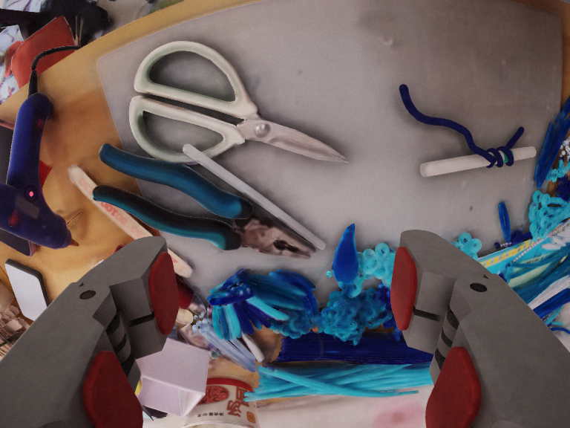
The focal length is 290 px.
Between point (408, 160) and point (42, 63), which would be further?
point (42, 63)

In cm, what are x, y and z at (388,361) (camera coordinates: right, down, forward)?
(13.7, 19.5, 32.8)

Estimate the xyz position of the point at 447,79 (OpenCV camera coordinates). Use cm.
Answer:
(13.4, -11.0, 19.1)

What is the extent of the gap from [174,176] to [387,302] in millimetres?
248

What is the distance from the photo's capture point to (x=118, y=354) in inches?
2.96

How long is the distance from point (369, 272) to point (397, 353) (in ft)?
0.523

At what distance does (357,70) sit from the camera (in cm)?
18.6

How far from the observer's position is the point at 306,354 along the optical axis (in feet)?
1.036

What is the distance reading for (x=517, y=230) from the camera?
0.281m

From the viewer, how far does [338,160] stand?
217 mm

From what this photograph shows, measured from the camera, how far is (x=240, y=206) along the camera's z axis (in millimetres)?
216

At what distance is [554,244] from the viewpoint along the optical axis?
11.46 inches

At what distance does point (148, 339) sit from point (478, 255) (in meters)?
0.357

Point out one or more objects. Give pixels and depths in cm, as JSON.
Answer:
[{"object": "scissors", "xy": [244, 107], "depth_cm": 18.3}, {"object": "teal handled pliers", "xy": [155, 172], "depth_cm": 19.0}, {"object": "blue glue gun", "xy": [22, 205], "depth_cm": 14.0}]

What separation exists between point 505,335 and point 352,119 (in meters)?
0.186

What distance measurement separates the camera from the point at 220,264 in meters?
0.265

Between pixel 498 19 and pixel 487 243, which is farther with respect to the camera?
pixel 487 243

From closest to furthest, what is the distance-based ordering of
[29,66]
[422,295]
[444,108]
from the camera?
[422,295], [444,108], [29,66]
